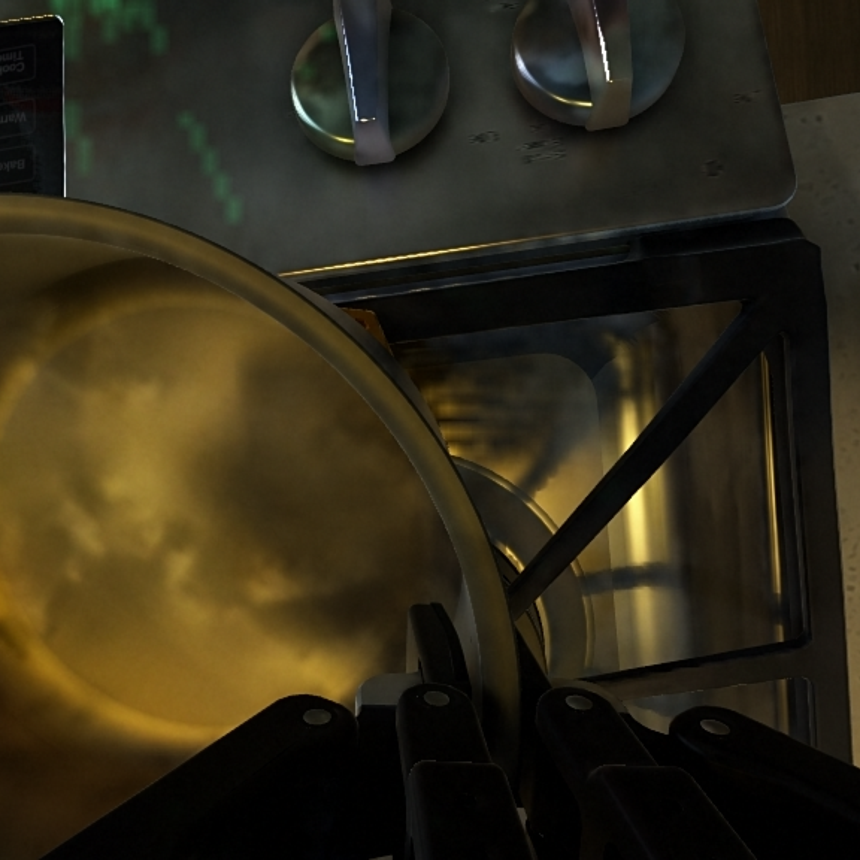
- camera to the range knob at pixel column 378, row 51 distance pls
Options: 23 cm | 15 cm
- 23 cm
- Looking at this frame, should the TCP go left to align with the range knob at pixel column 378, row 51?
Options: Yes | No
- Yes
- How much higher or lower than the tool line is the range knob at pixel column 378, row 51, as seen by the wrist camera?
Options: up by 14 cm | down by 14 cm
- up by 14 cm
